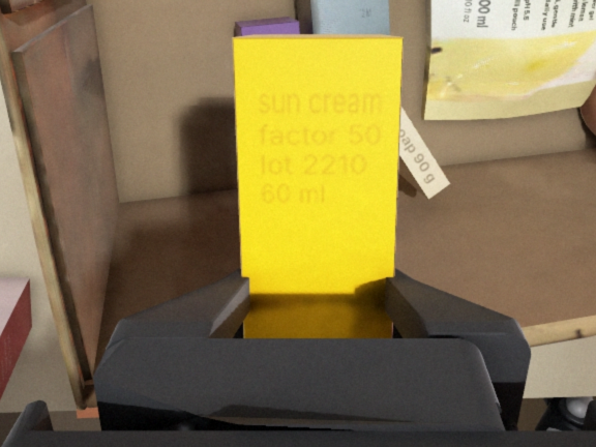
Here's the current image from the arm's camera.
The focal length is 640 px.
<question>Depth of the yellow small box at (337,157) from the viewer? I need it in cm. Use a full sentence.</question>
<answer>The yellow small box at (337,157) is at a depth of 15.7 cm.</answer>
<question>ok so the point at (590,139) and the point at (206,349), which one is further away from the camera in this shot
Use a full sentence.</question>
<answer>Checking the point at (590,139) against the point at (206,349), the farther from the camera turns out to be the point at (590,139).</answer>
<question>What's the spatial distance between the yellow small box at (337,157) and the point at (100,269)? I need it in cm. Use a full sentence.</question>
<answer>Between the yellow small box at (337,157) and the point at (100,269), the distance is 22.2 cm.</answer>
